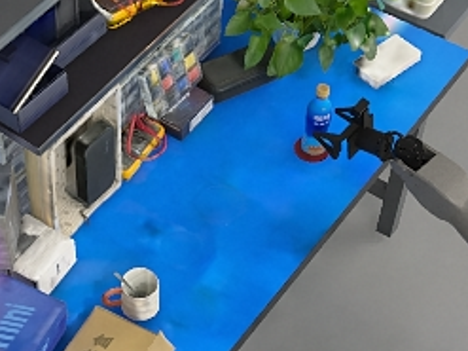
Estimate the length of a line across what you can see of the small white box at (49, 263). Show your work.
True span: about 10.9 cm
Edges: (28, 246), (64, 276)
Apparent span = sqrt((64 - 28)^2 + (276 - 246)^2) = 47 px
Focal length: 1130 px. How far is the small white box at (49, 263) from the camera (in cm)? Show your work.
Depth = focal length * true span / apparent span = 1130 * 10.9 / 47 = 262.1 cm
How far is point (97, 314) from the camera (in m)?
2.427
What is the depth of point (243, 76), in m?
2.848
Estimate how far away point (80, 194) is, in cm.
264.0
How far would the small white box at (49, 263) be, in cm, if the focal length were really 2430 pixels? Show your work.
Depth = focal length * true span / apparent span = 2430 * 10.9 / 47 = 563.6 cm
